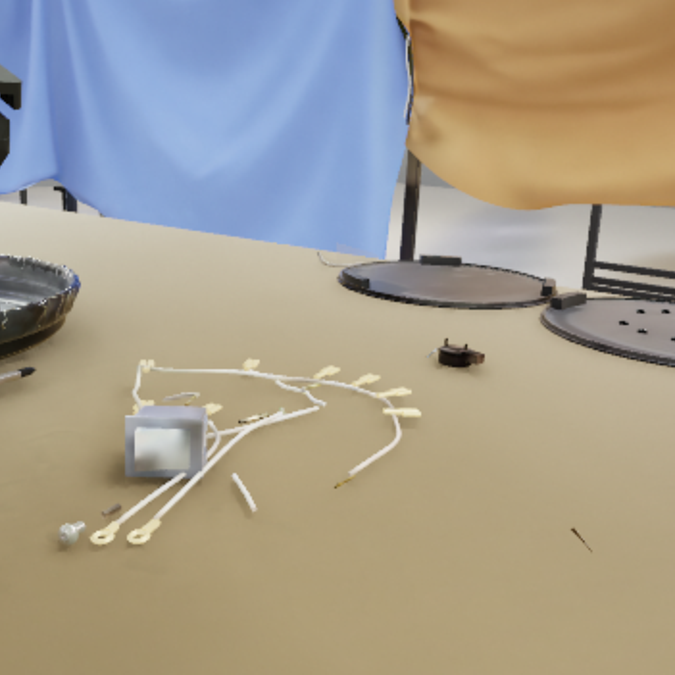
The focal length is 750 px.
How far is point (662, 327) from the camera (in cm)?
57.8
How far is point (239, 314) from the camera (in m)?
0.562
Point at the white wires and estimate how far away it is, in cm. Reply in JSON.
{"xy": [297, 379], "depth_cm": 40.6}
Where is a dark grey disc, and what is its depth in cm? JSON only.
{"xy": [425, 289], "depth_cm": 67.5}
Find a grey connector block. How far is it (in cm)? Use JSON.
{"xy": [168, 433], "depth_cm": 29.3}
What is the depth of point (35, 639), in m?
0.203
